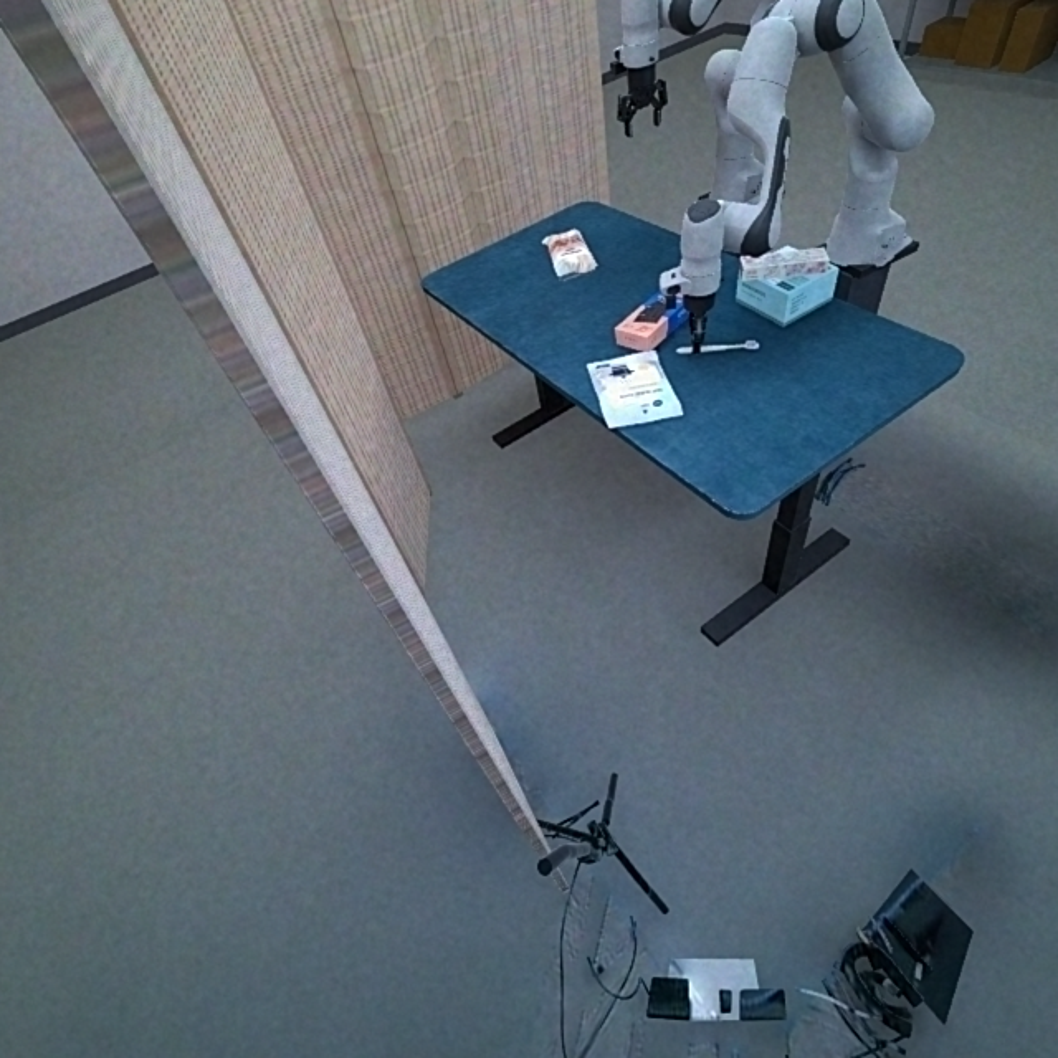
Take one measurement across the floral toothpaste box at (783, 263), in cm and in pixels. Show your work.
True size ≈ 20.8 cm
Endpoints: (739, 268), (829, 259)
Size in pixels = sqrt((829 - 739)^2 + (268 - 259)^2) = 90 px
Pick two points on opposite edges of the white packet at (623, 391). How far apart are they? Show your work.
True size ≈ 16.8 cm
Endpoints: (598, 397), (667, 382)
Size in pixels = sqrt((667 - 598)^2 + (397 - 382)^2) = 71 px
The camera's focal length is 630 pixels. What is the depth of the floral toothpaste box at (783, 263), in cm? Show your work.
Depth = focal length * true size / size in pixels = 630 * 20.8 / 90 = 145.6 cm
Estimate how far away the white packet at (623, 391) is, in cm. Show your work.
Depth = focal length * true size / size in pixels = 630 * 16.8 / 71 = 149.1 cm
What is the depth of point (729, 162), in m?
1.890
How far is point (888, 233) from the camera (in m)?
1.626
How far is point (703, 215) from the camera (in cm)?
128.7
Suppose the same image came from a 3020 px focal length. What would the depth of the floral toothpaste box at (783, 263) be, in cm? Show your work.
Depth = focal length * true size / size in pixels = 3020 * 20.8 / 90 = 698.0 cm
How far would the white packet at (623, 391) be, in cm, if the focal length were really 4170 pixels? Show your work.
Depth = focal length * true size / size in pixels = 4170 * 16.8 / 71 = 986.7 cm
